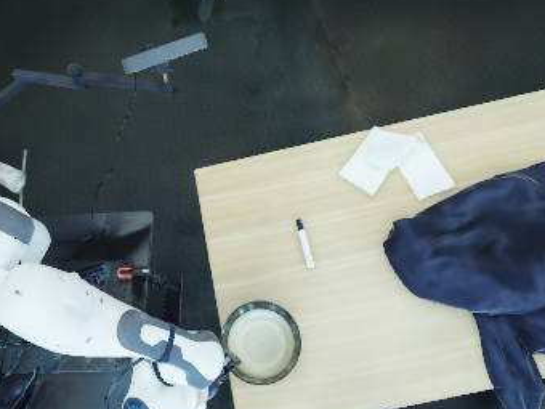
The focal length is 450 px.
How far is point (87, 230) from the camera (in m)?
1.40
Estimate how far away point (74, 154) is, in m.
2.44
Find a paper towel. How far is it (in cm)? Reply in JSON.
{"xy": [358, 170], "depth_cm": 134.1}
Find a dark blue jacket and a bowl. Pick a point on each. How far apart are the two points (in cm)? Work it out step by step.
Dark blue jacket: pixel (508, 247), depth ≈ 113.8 cm
Bowl: pixel (273, 348), depth ≈ 115.1 cm
Gap across the image ≈ 64.5 cm
Depth gap = 115.1 - 113.8 = 1.3 cm
Distance = √(gap across the image² + depth gap²) = √(64.5² + 1.3²) = 64.5 cm
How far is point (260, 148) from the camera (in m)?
2.29
